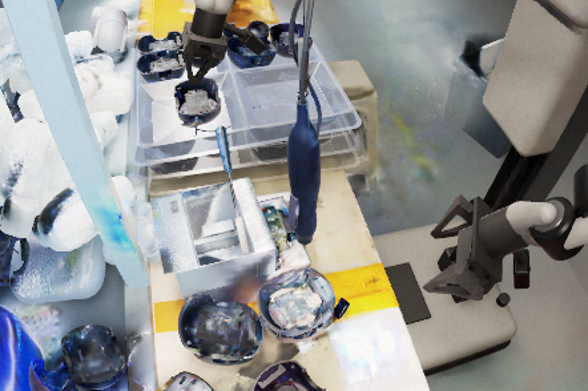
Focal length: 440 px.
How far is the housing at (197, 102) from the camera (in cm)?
79.2
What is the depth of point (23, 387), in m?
0.45
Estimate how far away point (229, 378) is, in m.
0.55
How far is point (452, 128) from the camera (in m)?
2.04
